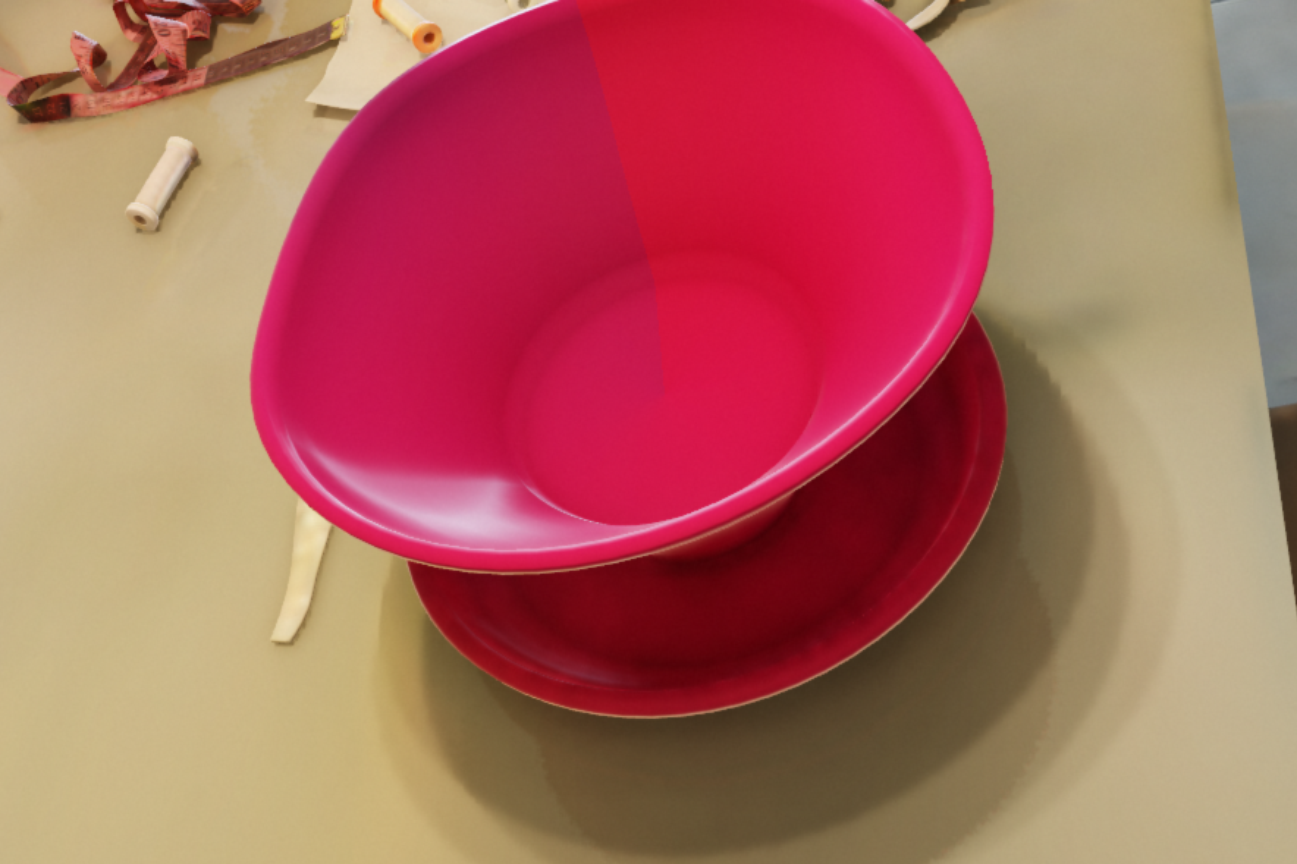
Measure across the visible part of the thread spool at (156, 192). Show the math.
Actual size ~ 6.1 cm
Edges: (136, 225), (188, 140)
Size in the image = sqrt((188 - 136)**2 + (225 - 140)**2) = 100 px
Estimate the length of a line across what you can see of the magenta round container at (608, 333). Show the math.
Actual size ~ 29.0 cm
Edges: (252, 359), (997, 359)
Size in the image = 997 - 252 = 745 px
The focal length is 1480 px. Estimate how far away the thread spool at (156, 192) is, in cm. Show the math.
Distance = focal length * actual size / size in the image = 1480 * 6.1 / 100 = 90.3 cm
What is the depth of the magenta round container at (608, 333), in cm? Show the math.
Distance = focal length * actual size / size in the image = 1480 * 29.0 / 745 = 57.6 cm
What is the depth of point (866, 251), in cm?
54.5
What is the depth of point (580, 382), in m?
0.620
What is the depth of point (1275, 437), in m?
0.935
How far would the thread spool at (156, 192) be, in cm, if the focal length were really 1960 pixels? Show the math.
Distance = focal length * actual size / size in the image = 1960 * 6.1 / 100 = 119.6 cm
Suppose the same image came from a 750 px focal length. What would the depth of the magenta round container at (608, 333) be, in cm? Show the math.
Distance = focal length * actual size / size in the image = 750 * 29.0 / 745 = 29.2 cm
